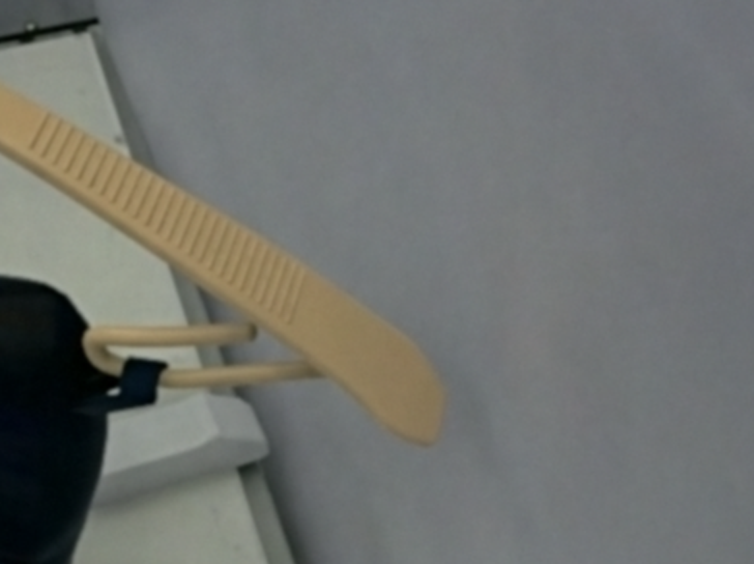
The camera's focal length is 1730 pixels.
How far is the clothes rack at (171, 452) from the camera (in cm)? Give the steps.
Actual span ≈ 3.3 cm
Edge pixels: (157, 409), (180, 482)
Span in pixels = √((180 - 157)² + (482 - 409)²) = 77 px
Distance from the camera = focal length · actual span / span in pixels = 1730 · 3.3 / 77 = 74.1 cm
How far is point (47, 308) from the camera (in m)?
0.459
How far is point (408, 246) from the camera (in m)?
0.527
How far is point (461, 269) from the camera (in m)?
0.475
